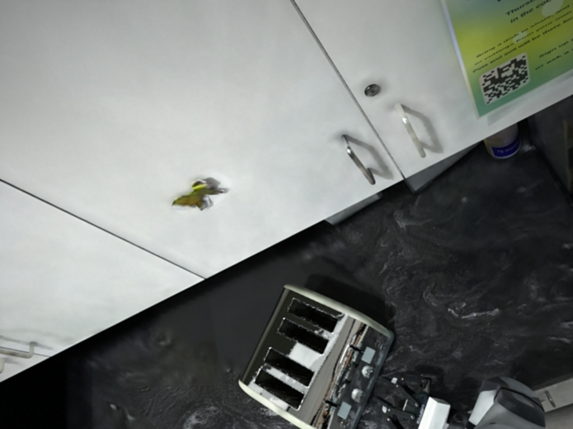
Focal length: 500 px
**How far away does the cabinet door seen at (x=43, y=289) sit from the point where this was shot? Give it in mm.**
818

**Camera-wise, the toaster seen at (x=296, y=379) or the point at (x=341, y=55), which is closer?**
point at (x=341, y=55)

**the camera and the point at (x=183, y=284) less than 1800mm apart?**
Yep.

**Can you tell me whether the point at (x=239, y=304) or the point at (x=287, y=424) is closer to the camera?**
point at (x=287, y=424)

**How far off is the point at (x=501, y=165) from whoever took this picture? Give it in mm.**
1214

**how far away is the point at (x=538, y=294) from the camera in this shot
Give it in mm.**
1063

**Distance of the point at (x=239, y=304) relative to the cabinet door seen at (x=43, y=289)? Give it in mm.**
670

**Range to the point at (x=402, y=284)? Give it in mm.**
1214

